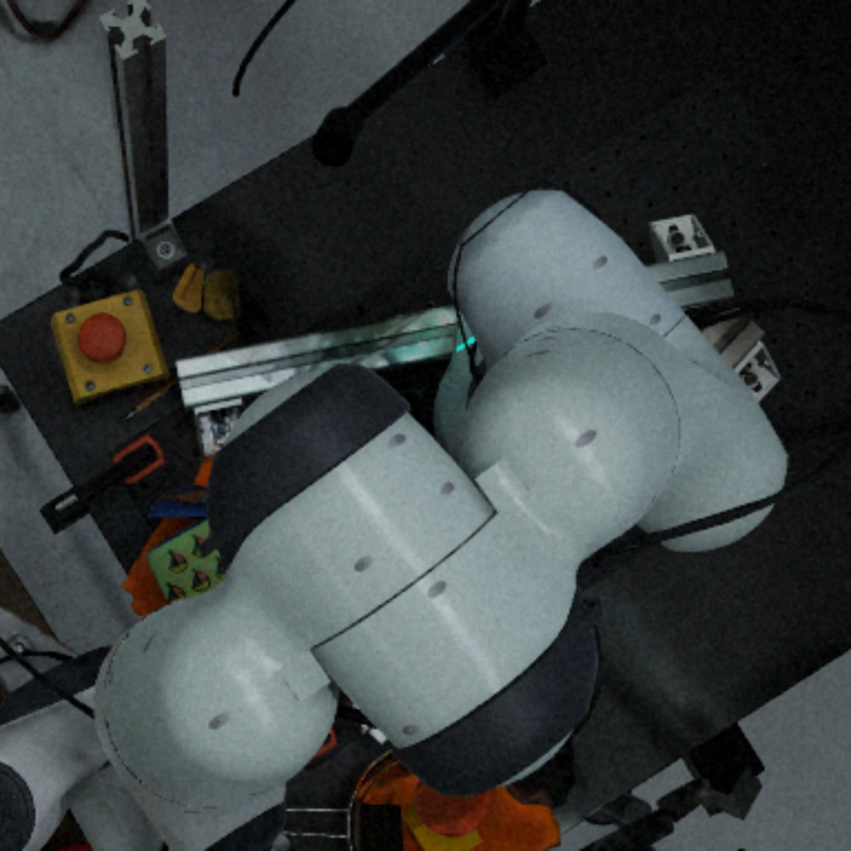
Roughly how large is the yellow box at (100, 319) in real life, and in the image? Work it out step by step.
Physical size ~ 9.7 cm
Edge pixels: (88, 279), (123, 394)
Size in the image = sqrt((123 - 88)**2 + (394 - 279)**2) = 120 px
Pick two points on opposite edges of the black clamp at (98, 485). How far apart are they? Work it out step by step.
Physical size ~ 11.0 cm
Edge pixels: (46, 520), (159, 445)
Size in the image = sqrt((159 - 46)**2 + (520 - 445)**2) = 136 px
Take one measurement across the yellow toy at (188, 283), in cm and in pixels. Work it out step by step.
Physical size ~ 3.8 cm
Edge pixels: (186, 310), (190, 263)
Size in the image = sqrt((190 - 186)**2 + (310 - 263)**2) = 47 px
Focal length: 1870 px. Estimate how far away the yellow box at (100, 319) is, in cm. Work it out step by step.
Distance from the camera = focal length * physical size / size in the image = 1870 * 9.7 / 120 = 151.2 cm
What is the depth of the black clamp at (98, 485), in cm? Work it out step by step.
Distance from the camera = focal length * physical size / size in the image = 1870 * 11.0 / 136 = 151.2 cm
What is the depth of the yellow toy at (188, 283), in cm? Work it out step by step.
Distance from the camera = focal length * physical size / size in the image = 1870 * 3.8 / 47 = 151.2 cm
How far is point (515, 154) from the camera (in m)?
1.575
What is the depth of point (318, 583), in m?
0.859
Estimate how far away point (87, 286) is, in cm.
151.4
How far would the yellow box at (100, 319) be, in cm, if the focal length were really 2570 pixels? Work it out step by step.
Distance from the camera = focal length * physical size / size in the image = 2570 * 9.7 / 120 = 207.7 cm
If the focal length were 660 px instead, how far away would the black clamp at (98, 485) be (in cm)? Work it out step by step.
Distance from the camera = focal length * physical size / size in the image = 660 * 11.0 / 136 = 53.4 cm
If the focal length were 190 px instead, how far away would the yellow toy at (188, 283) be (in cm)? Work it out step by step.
Distance from the camera = focal length * physical size / size in the image = 190 * 3.8 / 47 = 15.4 cm
